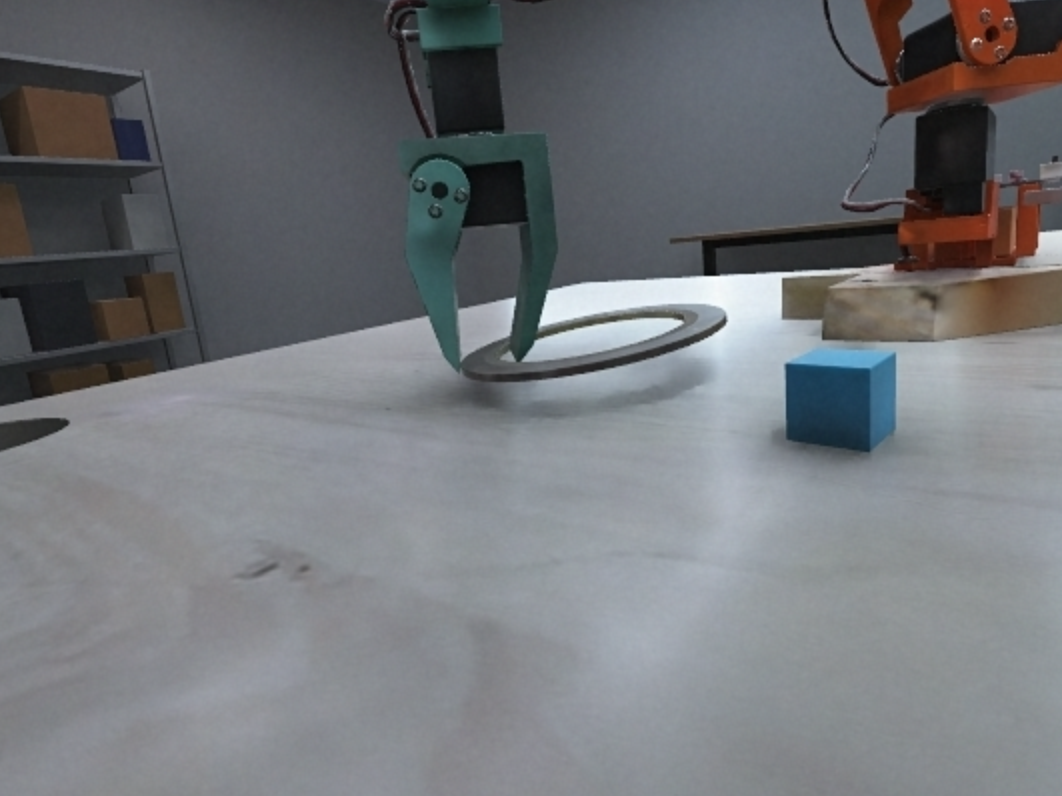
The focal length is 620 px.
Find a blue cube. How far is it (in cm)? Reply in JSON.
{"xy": [861, 405], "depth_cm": 14.0}
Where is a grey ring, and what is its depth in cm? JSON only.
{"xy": [495, 369], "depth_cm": 21.8}
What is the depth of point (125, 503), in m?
0.160
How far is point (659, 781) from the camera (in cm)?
6.3
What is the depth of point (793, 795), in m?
0.060
